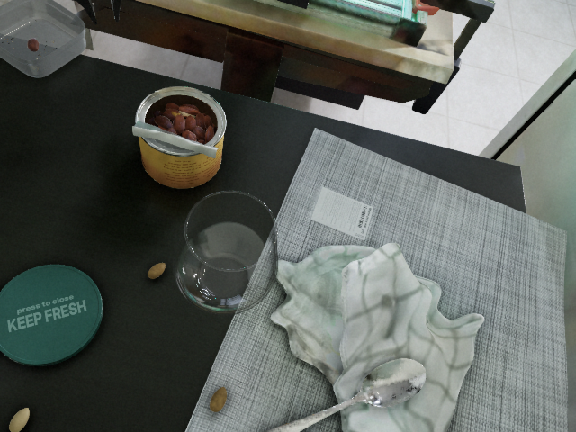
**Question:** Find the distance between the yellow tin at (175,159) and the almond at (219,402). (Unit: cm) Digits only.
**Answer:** 22.0

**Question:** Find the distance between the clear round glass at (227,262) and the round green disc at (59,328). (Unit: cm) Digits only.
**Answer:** 15.4

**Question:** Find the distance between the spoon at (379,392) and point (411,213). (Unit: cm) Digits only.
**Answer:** 20.6

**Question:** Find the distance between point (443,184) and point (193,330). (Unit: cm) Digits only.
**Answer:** 33.3

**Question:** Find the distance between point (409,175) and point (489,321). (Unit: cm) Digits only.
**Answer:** 18.5

